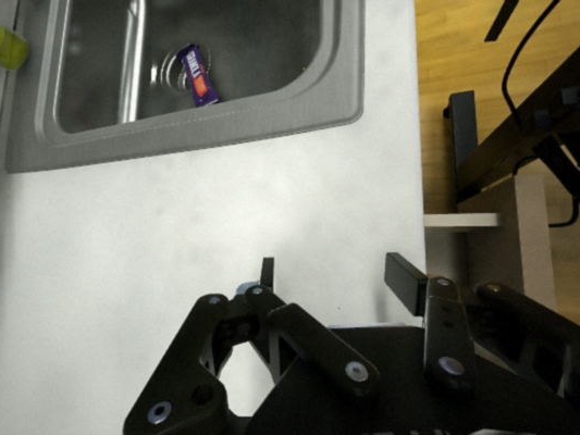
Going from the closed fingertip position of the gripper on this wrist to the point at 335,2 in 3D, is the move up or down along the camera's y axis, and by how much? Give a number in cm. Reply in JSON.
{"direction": "up", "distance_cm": 23.5}

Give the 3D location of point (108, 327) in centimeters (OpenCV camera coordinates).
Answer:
(-20.9, 12.7, 28.0)

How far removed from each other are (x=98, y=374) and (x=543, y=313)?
388mm

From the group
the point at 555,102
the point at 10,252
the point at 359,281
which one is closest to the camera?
the point at 359,281

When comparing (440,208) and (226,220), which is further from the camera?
(440,208)

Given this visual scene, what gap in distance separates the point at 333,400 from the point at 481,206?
29.4cm

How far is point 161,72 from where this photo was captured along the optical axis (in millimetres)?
485

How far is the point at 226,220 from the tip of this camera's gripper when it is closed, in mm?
121

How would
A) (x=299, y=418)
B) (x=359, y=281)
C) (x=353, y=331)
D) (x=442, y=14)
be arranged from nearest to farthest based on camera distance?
(x=299, y=418)
(x=353, y=331)
(x=359, y=281)
(x=442, y=14)

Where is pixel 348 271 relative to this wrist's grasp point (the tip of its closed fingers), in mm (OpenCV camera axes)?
(22, 13, 35)

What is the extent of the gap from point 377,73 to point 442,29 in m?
1.16

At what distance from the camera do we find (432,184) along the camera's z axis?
967 mm

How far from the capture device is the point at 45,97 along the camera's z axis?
0.38 m

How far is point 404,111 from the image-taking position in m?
0.20

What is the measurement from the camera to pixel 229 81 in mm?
424

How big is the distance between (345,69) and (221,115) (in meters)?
0.13

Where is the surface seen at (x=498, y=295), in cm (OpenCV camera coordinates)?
(8.6, 3.2, 10.5)

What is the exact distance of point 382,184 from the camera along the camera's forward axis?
20.3cm

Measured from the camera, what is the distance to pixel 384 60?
0.700 ft

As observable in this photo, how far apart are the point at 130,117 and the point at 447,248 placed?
580 millimetres

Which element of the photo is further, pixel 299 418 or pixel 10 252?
pixel 10 252

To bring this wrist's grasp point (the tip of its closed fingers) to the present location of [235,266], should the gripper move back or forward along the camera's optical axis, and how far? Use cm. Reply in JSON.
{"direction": "forward", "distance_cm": 6.8}

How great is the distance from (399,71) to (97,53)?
20.27 inches

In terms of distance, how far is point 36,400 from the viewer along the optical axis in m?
0.30

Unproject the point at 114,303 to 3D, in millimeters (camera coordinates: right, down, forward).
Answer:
(-202, 100, 281)

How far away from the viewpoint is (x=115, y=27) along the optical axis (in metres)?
0.46

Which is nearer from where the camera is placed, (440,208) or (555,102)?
(555,102)
